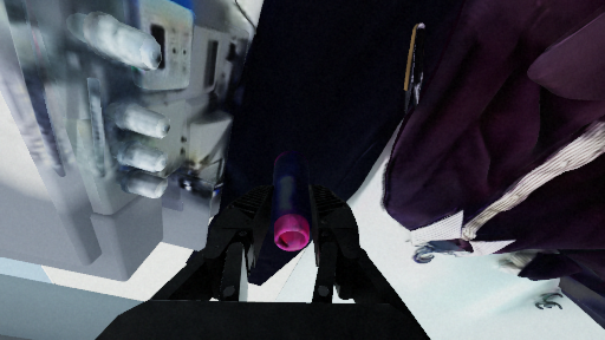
hey which is further back, point (408, 83) or point (28, 200)
From the camera's viewpoint, the farther of point (408, 83) and point (28, 200) is point (408, 83).

The thread snips at (409, 64) is how far from the camera?
The camera sees the thread snips at (409, 64) at a depth of 23.9 centimetres.

How distant is the sewing machine component at (212, 137) from the thread snips at (409, 64)?
Going straight from the thread snips at (409, 64) to the sewing machine component at (212, 137) covers 28.7 centimetres.

which one is more distant point (12, 47) or the sewing machine component at (212, 137)
Of point (12, 47) and the sewing machine component at (212, 137), the one with the larger depth is the sewing machine component at (212, 137).

Is the gap between the camera and point (201, 105) smaller than 40 centimetres? (yes/no)
yes

